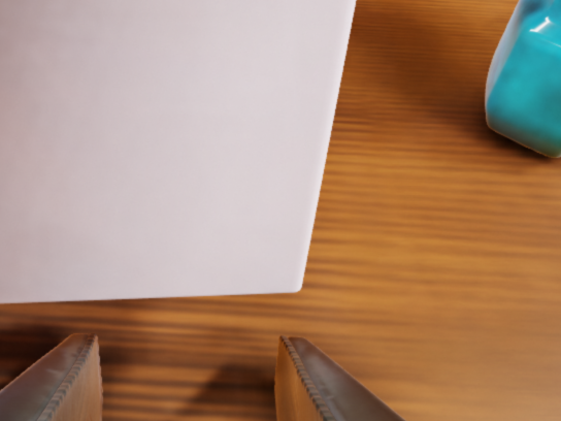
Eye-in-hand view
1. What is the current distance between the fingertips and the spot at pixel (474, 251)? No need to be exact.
About 0.06 metres
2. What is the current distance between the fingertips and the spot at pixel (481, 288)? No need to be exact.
About 0.06 metres
